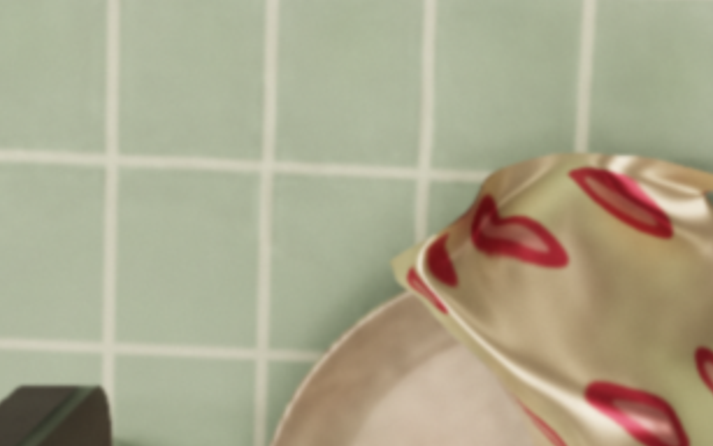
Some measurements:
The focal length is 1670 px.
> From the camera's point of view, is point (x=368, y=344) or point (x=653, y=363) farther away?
Point (x=368, y=344).
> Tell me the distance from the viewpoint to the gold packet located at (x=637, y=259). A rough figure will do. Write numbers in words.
Fourteen inches.
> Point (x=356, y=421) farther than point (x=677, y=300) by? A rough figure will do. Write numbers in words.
Two inches.
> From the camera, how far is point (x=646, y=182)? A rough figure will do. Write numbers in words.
Fifteen inches.
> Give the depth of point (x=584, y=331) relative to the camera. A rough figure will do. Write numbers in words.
Fourteen inches.
